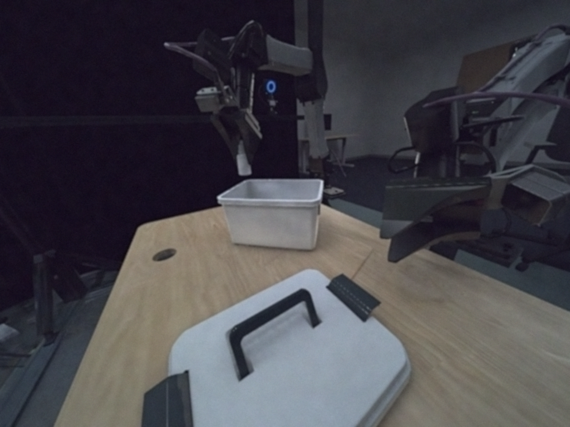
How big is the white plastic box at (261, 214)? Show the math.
Physical span ~ 21.8 cm
Edge pixels: (224, 214), (319, 214)
Span in pixels = 319 - 224 = 95 px
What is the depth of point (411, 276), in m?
0.325
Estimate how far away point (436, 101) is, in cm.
23.4
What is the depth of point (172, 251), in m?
0.462
